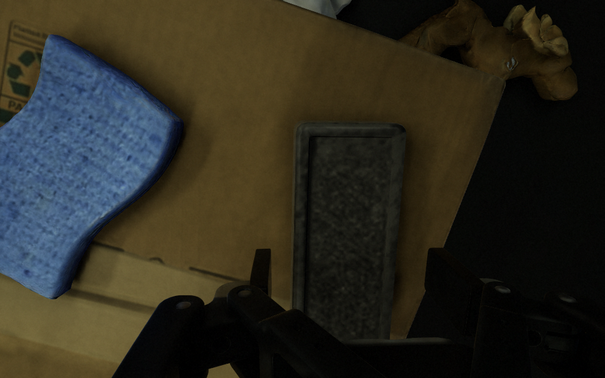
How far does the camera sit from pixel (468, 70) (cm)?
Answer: Pixel (468, 70) sits about 18.5 cm away.
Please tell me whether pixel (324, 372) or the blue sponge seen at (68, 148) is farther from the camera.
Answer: The farther one is the blue sponge seen at (68, 148).
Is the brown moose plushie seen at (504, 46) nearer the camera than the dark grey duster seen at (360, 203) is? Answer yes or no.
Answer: No
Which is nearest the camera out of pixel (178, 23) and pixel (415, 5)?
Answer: Pixel (178, 23) is the nearer one.
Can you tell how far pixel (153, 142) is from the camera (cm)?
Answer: 16.3 cm, roughly.
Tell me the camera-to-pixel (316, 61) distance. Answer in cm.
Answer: That's 17.9 cm.
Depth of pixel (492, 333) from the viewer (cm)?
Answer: The camera is 9.0 cm from pixel (492, 333).
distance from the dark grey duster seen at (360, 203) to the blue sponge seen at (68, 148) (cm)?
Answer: approx 14.0 cm
